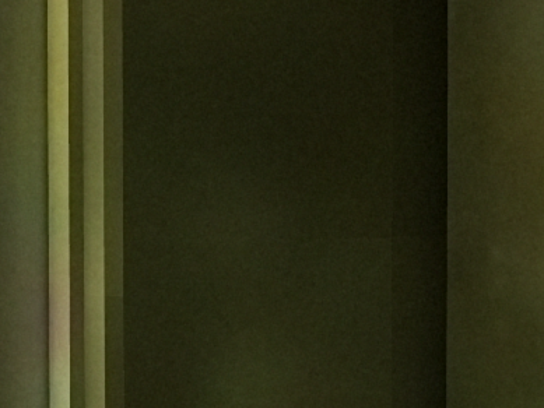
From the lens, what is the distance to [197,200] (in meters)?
2.13

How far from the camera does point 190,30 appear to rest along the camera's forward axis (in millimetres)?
2119

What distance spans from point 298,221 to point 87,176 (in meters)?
0.20

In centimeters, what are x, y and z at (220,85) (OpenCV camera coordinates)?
(-4.3, -9.9, 213.5)

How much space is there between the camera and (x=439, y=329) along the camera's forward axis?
2.26m

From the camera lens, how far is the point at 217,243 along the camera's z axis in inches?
84.19

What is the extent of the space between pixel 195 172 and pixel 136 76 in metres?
0.10

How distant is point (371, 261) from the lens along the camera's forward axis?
2220mm

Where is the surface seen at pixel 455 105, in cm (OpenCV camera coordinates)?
(16.2, -8.7, 224.8)

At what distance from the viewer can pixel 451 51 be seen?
2.25m

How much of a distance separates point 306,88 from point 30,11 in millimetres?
246

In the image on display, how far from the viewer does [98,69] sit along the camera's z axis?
2.08 metres

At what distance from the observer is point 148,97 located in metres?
2.10

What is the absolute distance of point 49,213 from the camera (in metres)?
2.14

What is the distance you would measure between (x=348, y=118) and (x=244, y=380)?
9.73 inches

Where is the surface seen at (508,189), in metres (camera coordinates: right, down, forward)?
(0.203, -0.013, 2.183)
